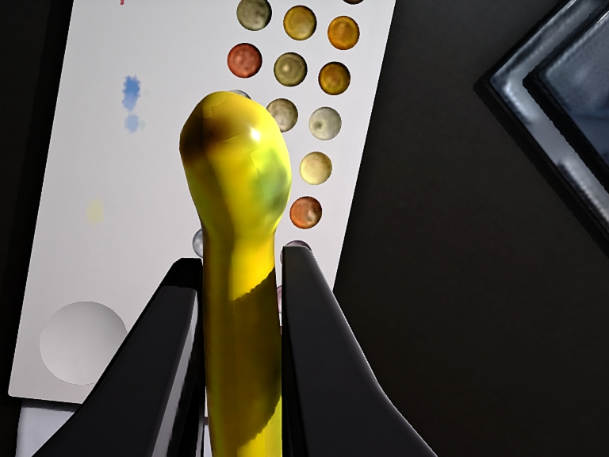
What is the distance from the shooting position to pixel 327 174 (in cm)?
29.3

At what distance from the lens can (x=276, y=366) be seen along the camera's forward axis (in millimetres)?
118

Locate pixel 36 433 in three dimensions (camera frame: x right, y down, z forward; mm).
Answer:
(-84, 64, 298)

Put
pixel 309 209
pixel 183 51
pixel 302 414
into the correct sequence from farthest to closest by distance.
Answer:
pixel 309 209
pixel 183 51
pixel 302 414

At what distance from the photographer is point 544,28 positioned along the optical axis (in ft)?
0.995

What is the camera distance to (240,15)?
27.5 centimetres

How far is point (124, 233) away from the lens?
11.01 inches

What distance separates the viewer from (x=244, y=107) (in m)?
0.094

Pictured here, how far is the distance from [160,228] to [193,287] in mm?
178

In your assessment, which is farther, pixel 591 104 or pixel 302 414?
pixel 591 104

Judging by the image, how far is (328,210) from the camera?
0.968 feet

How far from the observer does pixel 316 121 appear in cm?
28.9

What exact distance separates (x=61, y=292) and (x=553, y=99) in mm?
163

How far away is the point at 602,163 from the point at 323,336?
0.244m

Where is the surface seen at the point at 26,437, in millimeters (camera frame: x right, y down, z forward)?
(-87, 65, 297)

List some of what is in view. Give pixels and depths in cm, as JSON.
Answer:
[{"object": "yellow toothbrush", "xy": [238, 139], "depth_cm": 9.2}, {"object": "black rectangular slab", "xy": [583, 179], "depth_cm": 32.0}]

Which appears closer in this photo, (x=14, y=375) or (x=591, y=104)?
(x=14, y=375)

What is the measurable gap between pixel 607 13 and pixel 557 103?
0.102 ft
